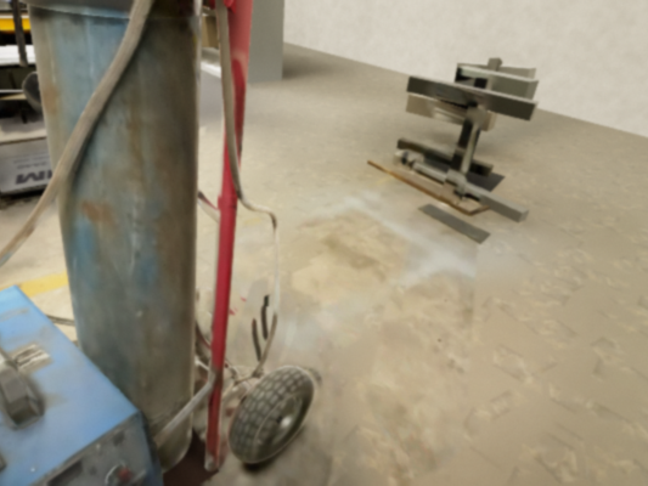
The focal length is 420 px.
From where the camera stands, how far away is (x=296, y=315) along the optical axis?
1.47 m

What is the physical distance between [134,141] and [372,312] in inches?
44.76

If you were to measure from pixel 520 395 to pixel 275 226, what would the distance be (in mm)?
912

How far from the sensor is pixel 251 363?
4.163 feet

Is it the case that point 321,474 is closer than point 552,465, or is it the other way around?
point 321,474

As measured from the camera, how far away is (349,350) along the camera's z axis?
1355mm

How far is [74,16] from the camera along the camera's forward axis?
1.487 ft

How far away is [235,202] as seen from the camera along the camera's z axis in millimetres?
647

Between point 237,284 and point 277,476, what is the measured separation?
739 mm

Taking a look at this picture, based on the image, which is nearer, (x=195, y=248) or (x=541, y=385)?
(x=195, y=248)

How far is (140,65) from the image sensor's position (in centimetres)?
49.4

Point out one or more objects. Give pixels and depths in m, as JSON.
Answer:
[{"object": "thin beige-grey hose", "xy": [226, 83], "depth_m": 0.500}]

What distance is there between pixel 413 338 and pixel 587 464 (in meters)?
0.55

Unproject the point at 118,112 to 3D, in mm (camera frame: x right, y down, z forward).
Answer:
(-259, -164, 510)

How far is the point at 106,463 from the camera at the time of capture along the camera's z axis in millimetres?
581

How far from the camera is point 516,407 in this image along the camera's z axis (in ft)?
4.05

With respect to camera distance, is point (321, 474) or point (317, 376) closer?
point (321, 474)

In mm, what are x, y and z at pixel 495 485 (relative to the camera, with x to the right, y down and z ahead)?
(416, 592, 1038)
